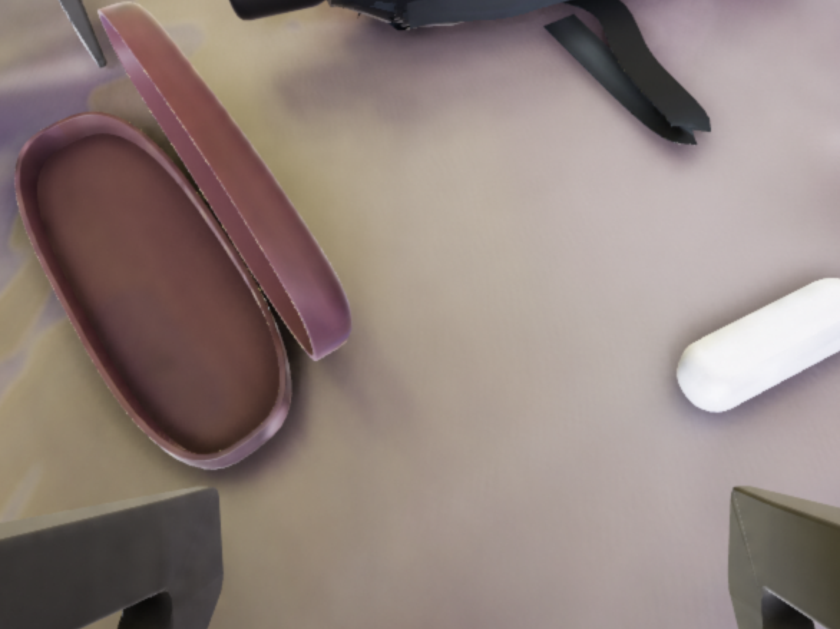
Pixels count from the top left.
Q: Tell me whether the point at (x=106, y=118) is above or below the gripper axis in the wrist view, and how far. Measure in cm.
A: 5.0 centimeters up
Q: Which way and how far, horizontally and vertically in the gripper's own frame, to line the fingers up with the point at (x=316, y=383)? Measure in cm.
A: 6.4 centimeters to the left, 3.7 centimeters down
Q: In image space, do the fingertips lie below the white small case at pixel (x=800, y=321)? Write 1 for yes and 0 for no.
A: 1
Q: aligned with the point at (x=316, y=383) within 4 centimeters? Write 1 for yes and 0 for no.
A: 0
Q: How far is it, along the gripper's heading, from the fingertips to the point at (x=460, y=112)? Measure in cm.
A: 23.4 centimeters
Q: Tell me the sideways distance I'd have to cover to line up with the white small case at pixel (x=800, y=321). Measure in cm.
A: 9.5 centimeters to the right
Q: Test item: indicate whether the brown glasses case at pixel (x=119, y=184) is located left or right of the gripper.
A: left
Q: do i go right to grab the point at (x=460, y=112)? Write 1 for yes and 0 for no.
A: 0
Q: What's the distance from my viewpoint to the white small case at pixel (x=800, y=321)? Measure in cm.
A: 25.9 centimeters
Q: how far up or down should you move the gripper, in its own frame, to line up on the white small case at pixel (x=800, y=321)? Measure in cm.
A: 1.5 centimeters down
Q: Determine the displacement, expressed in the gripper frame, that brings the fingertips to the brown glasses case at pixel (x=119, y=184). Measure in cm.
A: 14.9 centimeters to the left, 2.5 centimeters up, 20.6 centimeters forward
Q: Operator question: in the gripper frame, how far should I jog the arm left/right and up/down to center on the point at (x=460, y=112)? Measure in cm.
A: 2.1 centimeters to the left, 5.1 centimeters up
